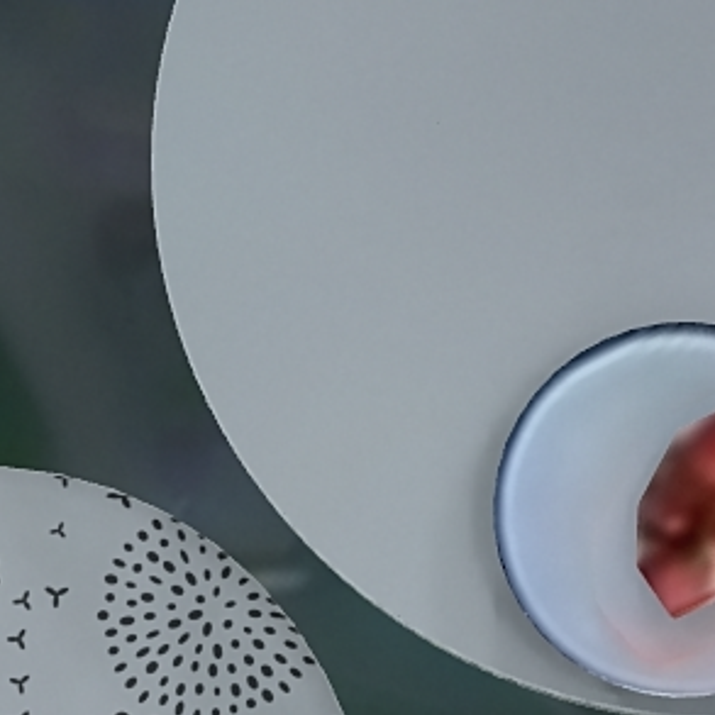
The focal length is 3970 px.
| closer to viewer the red chunk seen at 706,508 vs the surface at 76,523 | the red chunk seen at 706,508 |
| distance the surface at 67,528 to the red chunk seen at 706,508 | 0.39 metres |
| viewer distance to the surface at 20,606 | 1.92 metres |
| the surface at 67,528 to the surface at 674,669 depth separation | 0.26 metres |
| estimated depth of the surface at 655,452 | 1.69 metres |
